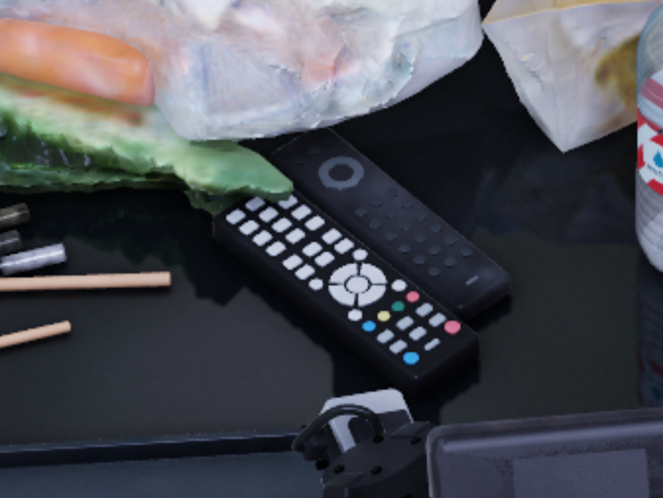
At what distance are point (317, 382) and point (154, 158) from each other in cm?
16.0

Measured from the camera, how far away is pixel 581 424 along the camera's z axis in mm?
1887

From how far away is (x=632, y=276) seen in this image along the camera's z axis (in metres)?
2.78

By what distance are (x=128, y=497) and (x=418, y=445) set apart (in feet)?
1.10

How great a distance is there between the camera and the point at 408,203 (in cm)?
280.3

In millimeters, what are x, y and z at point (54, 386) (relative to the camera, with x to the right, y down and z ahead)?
(-145, 72, 2743)

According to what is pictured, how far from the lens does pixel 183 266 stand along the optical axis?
2.80 m

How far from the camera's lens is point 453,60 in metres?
2.80

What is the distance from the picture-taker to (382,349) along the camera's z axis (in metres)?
2.73

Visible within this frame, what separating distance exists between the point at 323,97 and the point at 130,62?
0.11 m

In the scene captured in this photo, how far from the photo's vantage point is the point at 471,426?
6.221ft

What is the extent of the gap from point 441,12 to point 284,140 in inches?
5.09

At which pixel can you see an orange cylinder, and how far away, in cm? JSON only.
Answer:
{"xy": [120, 75], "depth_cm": 282.3}

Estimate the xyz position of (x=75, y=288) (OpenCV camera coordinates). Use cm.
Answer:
(-13.6, 2.1, 278.9)

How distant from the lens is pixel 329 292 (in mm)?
2756

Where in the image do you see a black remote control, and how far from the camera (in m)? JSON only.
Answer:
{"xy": [325, 258], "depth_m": 2.772}
